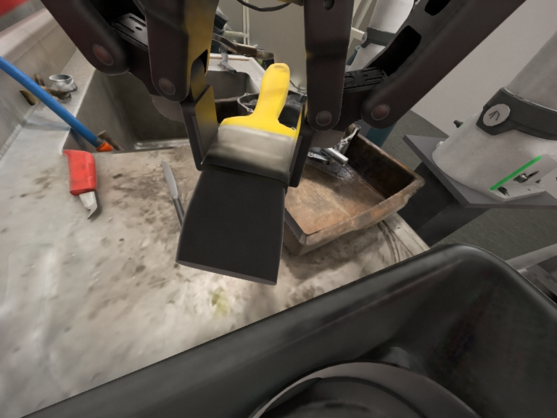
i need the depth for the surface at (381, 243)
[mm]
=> 334
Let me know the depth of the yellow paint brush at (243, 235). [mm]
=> 74
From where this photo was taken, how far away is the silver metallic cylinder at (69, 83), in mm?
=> 484
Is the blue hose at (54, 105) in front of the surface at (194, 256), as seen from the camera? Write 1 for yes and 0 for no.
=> 0
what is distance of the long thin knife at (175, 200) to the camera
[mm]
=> 317
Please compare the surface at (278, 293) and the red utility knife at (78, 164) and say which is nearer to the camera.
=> surface at (278, 293)
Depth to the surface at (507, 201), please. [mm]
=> 362
